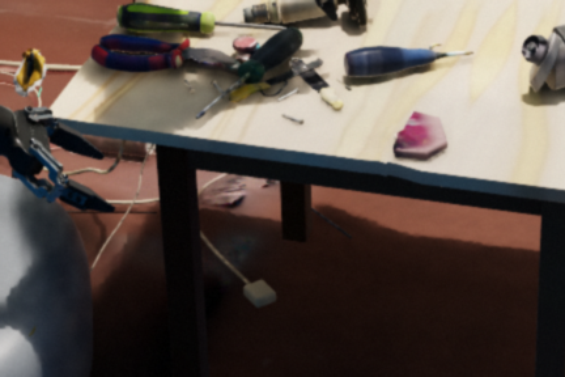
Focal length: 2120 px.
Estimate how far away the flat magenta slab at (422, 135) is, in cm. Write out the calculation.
Physical span ≈ 5.8 cm
Opposite edges: (395, 133), (445, 138)
Span in the image = √((445 - 395)² + (138 - 133)²) = 50 px
Depth = focal length × physical span / span in the image = 2120 × 5.8 / 50 = 245.9 cm
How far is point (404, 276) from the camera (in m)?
3.093
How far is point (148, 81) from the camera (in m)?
2.581
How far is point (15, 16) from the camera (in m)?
3.786
